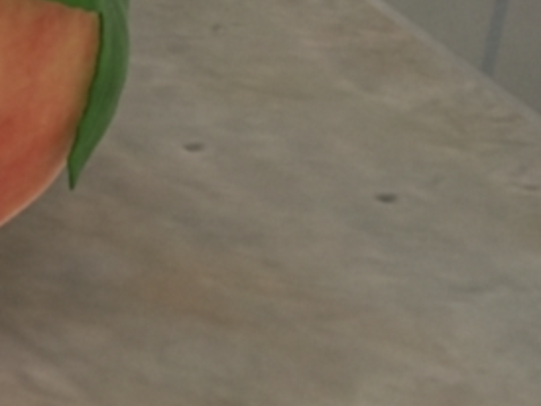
- camera depth of the surface at (172, 341): 41.4 centimetres
- the surface at (366, 369) range from camera: 41.5 centimetres
- the surface at (26, 237) camera range: 42.7 centimetres
- the surface at (315, 24) depth estimate: 48.4 centimetres
- Euclidean the surface at (26, 237)–the surface at (461, 239): 5.1 centimetres
- range to the surface at (124, 247): 42.9 centimetres
